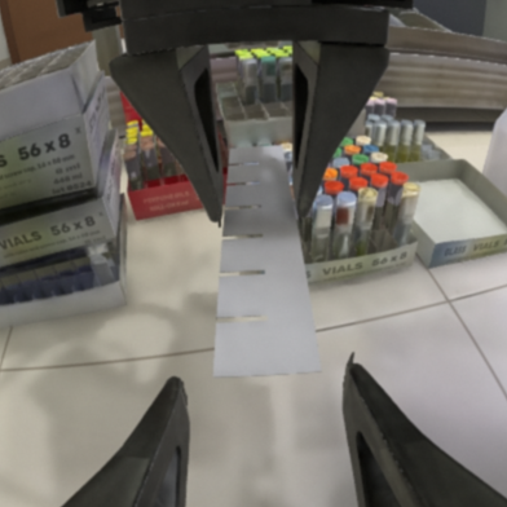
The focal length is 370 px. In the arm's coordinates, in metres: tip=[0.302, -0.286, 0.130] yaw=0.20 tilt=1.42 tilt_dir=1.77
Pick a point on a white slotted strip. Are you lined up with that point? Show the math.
White slotted strip: at (277, 246)
Spot straight below the gripper: (271, 485)
Error right in the picture ≈ 0.007 m
Error up in the picture ≈ 0.050 m
Picture right, in the arm's axes = (cos(yaw), sin(yaw)) = (cos(0.20), sin(0.20)) = (0.980, 0.199)
Picture up, in the arm's axes = (-sin(yaw), cos(yaw)) = (-0.199, 0.980)
Move = error right * picture right + error up * picture up = 0.007 * (0.980, 0.199) + 0.050 * (-0.199, 0.980) = (-0.003, 0.050) m
New position = tip + move = (0.302, -0.286) + (-0.003, 0.050) = (0.299, -0.236) m
Distance to move = sqrt((-0.003)^2 + 0.050^2) = 0.050 m
Lined up (within 0.02 m)? 0.050 >= 0.02, so no
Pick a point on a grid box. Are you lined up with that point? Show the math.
Grid box: at (40, 93)
Spot straight below the gripper: (271, 485)
Error right in the picture ≈ -0.117 m
Error up in the picture ≈ 0.137 m
Picture right, in the arm's axes = (cos(yaw), sin(yaw)) = (cos(0.20), sin(0.20)) = (0.980, 0.199)
Picture up, in the arm's axes = (-sin(yaw), cos(yaw)) = (-0.199, 0.980)
Move = error right * picture right + error up * picture up = -0.117 * (0.980, 0.199) + 0.137 * (-0.199, 0.980) = (-0.142, 0.111) m
New position = tip + move = (0.302, -0.286) + (-0.142, 0.111) = (0.160, -0.175) m
Distance to move = sqrt((-0.142)^2 + 0.111^2) = 0.180 m
Lined up (within 0.02 m)? 0.180 >= 0.02, so no
